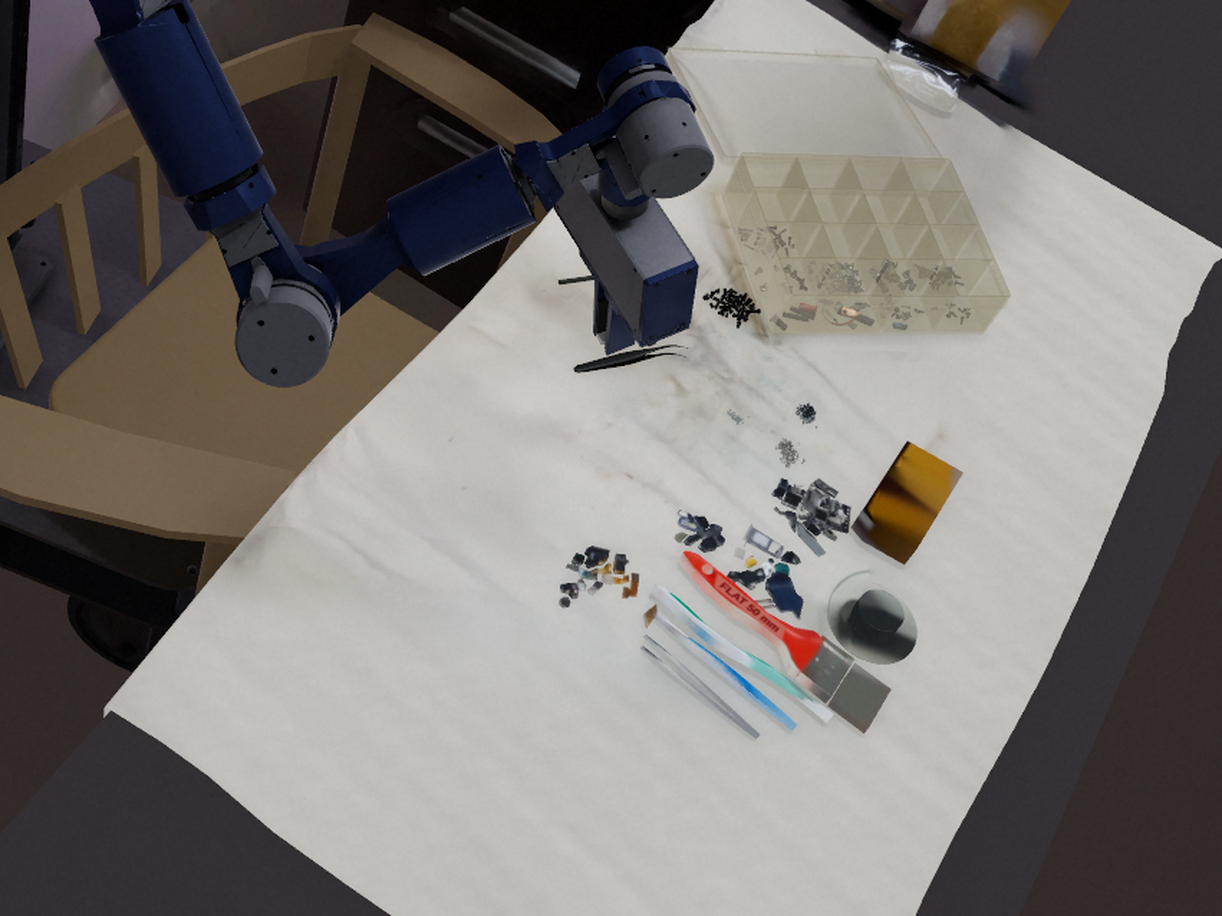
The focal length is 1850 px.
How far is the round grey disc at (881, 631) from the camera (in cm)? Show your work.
Physical size ≈ 8.1 cm
Edges: (837, 588), (906, 656)
Size in pixels = √((906 − 837)² + (656 − 588)²) = 97 px
Distance from the camera = focal length × physical size ÷ size in pixels = 1850 × 8.1 ÷ 97 = 154.5 cm
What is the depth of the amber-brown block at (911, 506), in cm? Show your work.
Physical size ≈ 5.8 cm
Edges: (877, 485), (934, 520)
Size in pixels = √((934 − 877)² + (520 − 485)²) = 67 px
Distance from the camera = focal length × physical size ÷ size in pixels = 1850 × 5.8 ÷ 67 = 160.1 cm
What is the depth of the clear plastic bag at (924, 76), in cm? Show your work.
Physical size ≈ 8.6 cm
Edges: (888, 56), (957, 95)
Size in pixels = √((957 − 888)² + (95 − 56)²) = 79 px
Distance from the camera = focal length × physical size ÷ size in pixels = 1850 × 8.6 ÷ 79 = 201.4 cm
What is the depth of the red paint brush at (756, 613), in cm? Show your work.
Physical size ≈ 20.6 cm
Edges: (682, 553), (877, 712)
Size in pixels = √((877 − 682)² + (712 − 553)²) = 252 px
Distance from the camera = focal length × physical size ÷ size in pixels = 1850 × 20.6 ÷ 252 = 151.2 cm
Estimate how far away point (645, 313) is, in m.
1.395
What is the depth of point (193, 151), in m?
1.193
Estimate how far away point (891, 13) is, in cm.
204.4
